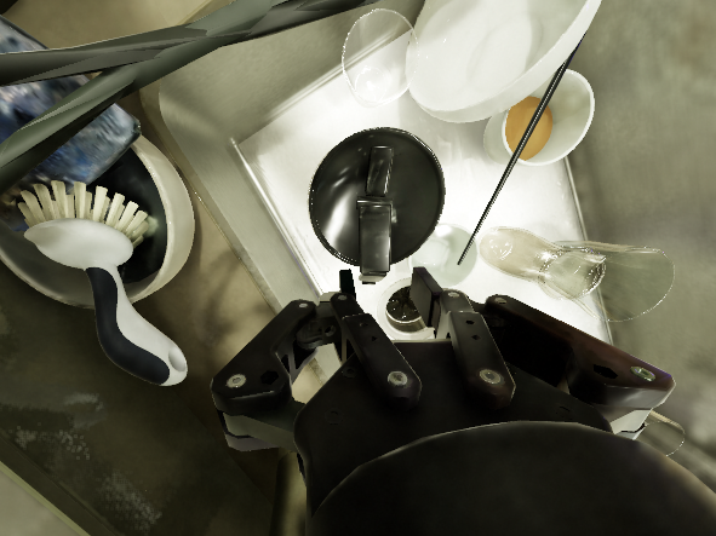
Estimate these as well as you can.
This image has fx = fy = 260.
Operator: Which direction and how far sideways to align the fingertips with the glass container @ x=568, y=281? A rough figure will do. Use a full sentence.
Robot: Lining my fingers up with the glass container @ x=568, y=281 takes a sideways move of 21 centimetres to the right.
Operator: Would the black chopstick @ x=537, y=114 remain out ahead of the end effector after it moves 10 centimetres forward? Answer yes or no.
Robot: Yes.
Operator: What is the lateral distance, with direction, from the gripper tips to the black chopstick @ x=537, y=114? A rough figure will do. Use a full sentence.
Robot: Laterally, the black chopstick @ x=537, y=114 lies away from the gripper tips by 18 centimetres to the right.
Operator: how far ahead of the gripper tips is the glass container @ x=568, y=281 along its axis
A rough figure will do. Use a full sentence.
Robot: Along where the gripper points, the separation between its tips and the glass container @ x=568, y=281 is 9 centimetres.
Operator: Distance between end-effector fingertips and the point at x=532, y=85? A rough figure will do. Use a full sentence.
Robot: The distance from the fingertips to the point at x=532, y=85 is 23 centimetres.
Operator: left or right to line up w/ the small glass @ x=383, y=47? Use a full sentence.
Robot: To center on the small glass @ x=383, y=47, the arm must translate right.
